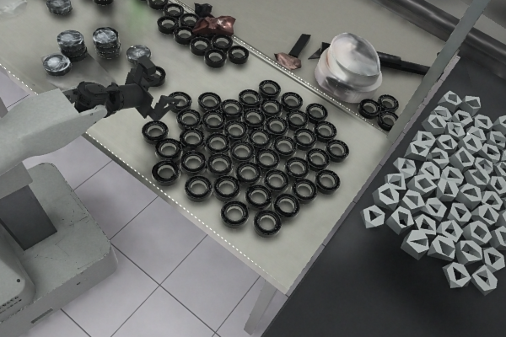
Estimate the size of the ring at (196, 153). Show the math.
Physical size ≈ 7.2 cm
Opposite edges: (179, 163), (206, 163)
Apparent size = 206 - 179 = 27 px
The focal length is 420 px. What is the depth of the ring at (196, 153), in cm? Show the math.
Depth = focal length · physical size / apparent size = 420 · 7.2 / 27 = 112.0 cm
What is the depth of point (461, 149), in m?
1.341
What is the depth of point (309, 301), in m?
1.024
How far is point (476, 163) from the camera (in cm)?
134.1
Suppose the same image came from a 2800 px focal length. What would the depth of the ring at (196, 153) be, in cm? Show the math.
Depth = focal length · physical size / apparent size = 2800 · 7.2 / 27 = 746.7 cm
